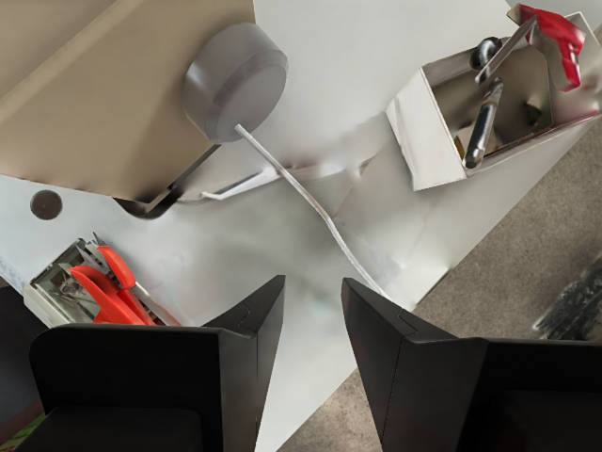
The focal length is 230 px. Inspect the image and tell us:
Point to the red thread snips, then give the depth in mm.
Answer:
[121,302], 180 mm

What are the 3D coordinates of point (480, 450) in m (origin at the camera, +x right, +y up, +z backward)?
(0.031, -0.039, -0.041)

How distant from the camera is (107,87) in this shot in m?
0.10

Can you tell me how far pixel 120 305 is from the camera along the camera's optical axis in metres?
0.18

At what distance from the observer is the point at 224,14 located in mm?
109

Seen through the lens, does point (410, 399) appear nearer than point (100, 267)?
Yes

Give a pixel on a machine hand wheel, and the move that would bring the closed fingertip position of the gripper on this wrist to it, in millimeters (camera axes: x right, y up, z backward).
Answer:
[220,87], offset (-44, 94, 1)

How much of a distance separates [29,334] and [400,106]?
46.6 cm

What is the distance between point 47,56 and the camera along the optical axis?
77 millimetres

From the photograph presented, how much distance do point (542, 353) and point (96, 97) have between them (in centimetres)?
15.3

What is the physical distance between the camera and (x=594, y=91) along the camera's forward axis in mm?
174

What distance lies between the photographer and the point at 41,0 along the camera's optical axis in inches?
2.69

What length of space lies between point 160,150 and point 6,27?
0.273 feet

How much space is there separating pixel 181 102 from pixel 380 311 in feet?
0.48

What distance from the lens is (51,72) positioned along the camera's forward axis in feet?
0.26

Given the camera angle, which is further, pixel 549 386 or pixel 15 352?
pixel 15 352

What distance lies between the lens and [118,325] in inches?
1.40

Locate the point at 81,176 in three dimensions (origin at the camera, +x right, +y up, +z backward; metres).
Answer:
(-0.113, 0.025, -0.120)

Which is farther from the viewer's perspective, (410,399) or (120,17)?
(120,17)
